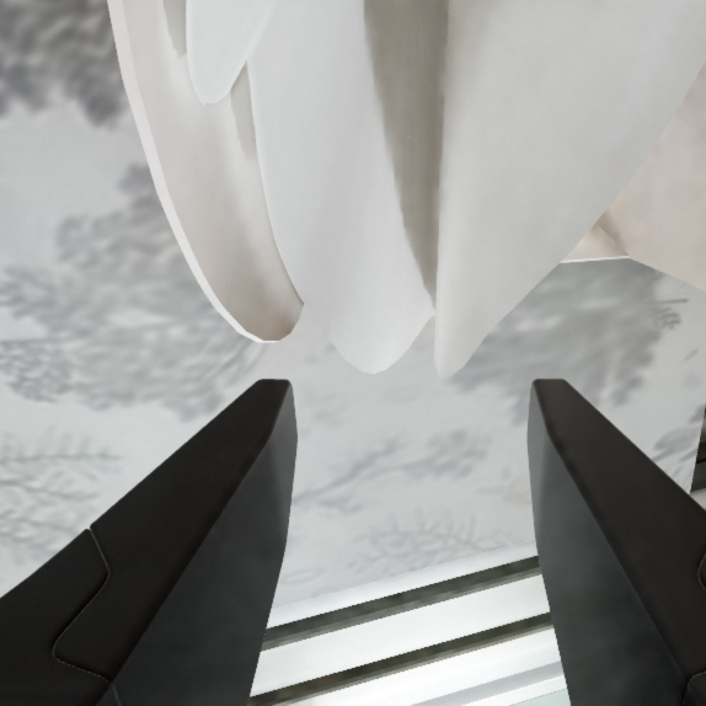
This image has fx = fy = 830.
Input: From the tips of the fingers, how far forward along the approach axis is the point at (x=130, y=182)? (in mm) Digits only.
Output: 56
Input: For alignment with the point at (x=130, y=182), would you move the gripper left or right?
Output: left
Input: Lateral shift needed to align the end effector with the point at (x=319, y=380)? (in mm) Digits only. Use signs: + is right.
Output: -22
Input: In the direction the fingers point, how far is the point at (x=319, y=380) ahead of the jaws? (in mm) Digits only.
Output: 67
